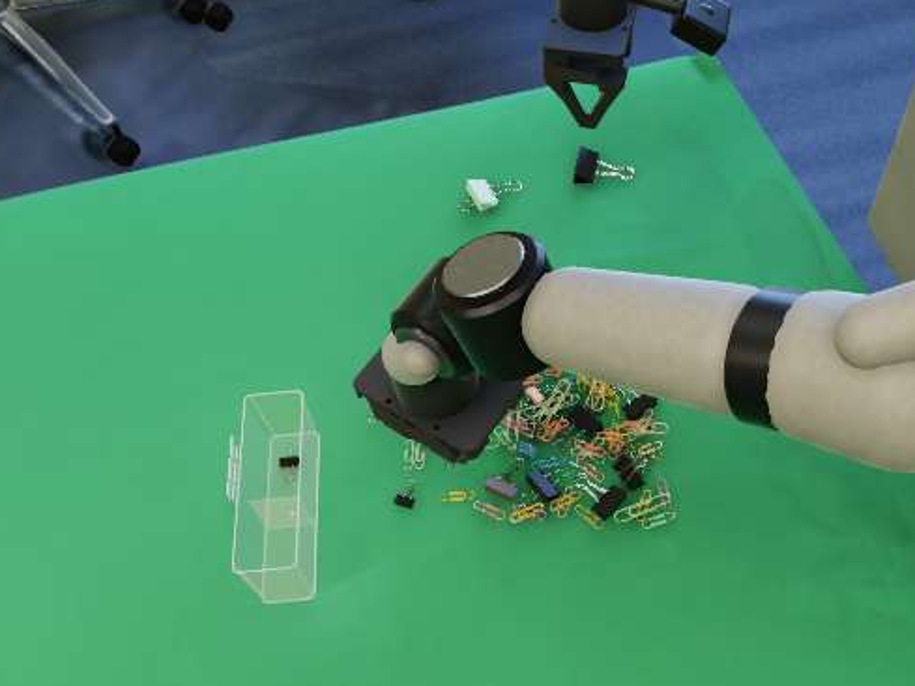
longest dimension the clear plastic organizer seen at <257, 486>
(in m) Around 0.16 metres
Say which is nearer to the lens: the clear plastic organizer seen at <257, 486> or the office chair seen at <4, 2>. The clear plastic organizer
